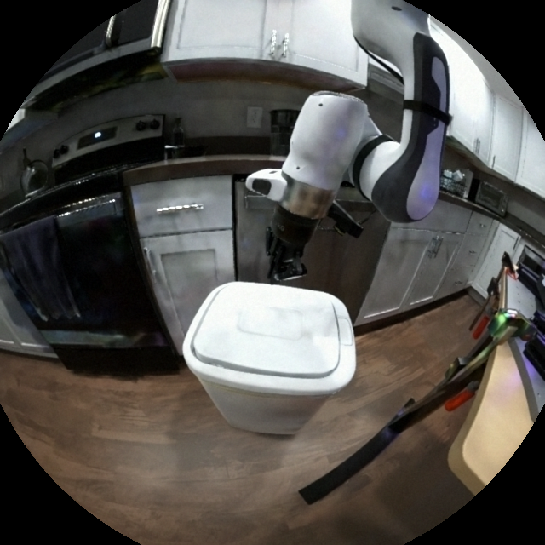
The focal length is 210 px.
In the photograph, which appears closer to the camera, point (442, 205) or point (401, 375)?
point (442, 205)

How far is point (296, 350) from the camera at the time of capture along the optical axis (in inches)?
15.79

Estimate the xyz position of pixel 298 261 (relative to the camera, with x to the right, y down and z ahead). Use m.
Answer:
(0.042, -0.019, 0.337)

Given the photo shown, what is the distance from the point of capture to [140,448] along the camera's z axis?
52.6 cm

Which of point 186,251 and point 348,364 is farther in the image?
point 186,251

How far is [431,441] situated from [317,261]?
3.515 ft

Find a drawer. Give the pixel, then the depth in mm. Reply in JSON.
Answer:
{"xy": [209, 197], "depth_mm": 534}

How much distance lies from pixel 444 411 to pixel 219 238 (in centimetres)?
138.8

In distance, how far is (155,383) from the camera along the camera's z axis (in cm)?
81.5

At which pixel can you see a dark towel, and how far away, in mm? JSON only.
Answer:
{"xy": [54, 277], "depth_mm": 391}

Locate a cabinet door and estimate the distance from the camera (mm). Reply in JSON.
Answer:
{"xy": [386, 295], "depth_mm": 1021}

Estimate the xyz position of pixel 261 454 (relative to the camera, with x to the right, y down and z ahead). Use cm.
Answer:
(-4.2, 72.5, 60.7)

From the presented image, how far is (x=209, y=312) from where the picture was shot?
482 mm

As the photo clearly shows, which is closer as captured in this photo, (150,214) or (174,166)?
(174,166)

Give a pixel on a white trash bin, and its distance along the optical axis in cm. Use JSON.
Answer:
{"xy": [295, 366], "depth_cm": 37.0}

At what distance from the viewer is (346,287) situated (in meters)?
0.878

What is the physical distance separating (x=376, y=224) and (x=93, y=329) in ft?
4.098

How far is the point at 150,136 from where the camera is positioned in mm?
736

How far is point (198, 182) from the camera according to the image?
504mm

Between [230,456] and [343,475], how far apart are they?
0.442 meters

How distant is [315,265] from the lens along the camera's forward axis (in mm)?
762
